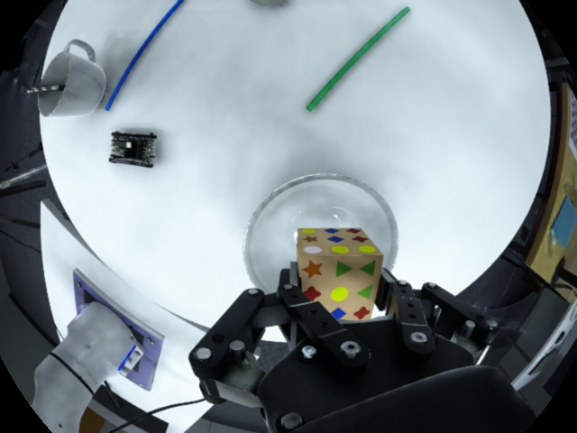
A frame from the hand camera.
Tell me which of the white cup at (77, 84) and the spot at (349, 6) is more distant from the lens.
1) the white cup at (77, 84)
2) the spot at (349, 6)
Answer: 2
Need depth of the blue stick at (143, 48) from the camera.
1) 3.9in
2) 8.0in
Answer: 2
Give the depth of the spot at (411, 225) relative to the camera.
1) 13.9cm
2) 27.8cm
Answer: 2
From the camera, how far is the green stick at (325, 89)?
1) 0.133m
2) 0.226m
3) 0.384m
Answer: 2
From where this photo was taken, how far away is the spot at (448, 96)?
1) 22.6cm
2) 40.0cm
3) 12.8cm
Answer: 1
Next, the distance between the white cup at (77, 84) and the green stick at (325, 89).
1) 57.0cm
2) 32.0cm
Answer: 2
